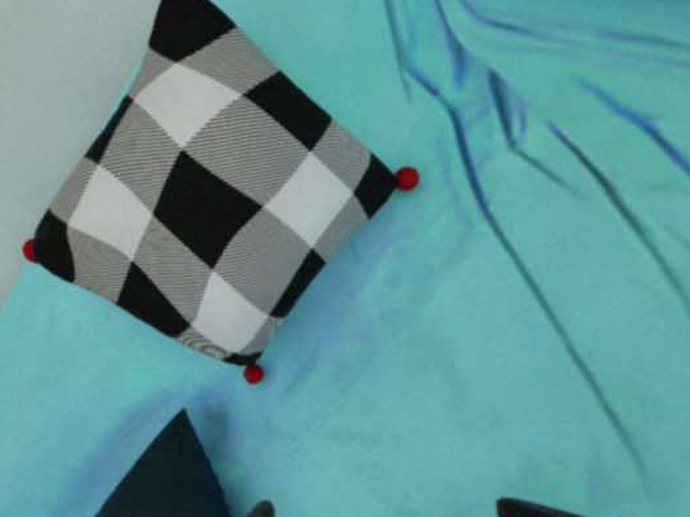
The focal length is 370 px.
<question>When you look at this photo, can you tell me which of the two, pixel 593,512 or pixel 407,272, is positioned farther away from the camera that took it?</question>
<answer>Pixel 407,272.</answer>
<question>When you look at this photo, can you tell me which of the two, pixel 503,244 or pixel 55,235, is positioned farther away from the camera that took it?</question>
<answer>Pixel 503,244.</answer>
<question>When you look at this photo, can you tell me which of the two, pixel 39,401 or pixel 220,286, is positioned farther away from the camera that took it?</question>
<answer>Pixel 39,401.</answer>
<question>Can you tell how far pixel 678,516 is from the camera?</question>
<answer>342 millimeters.</answer>
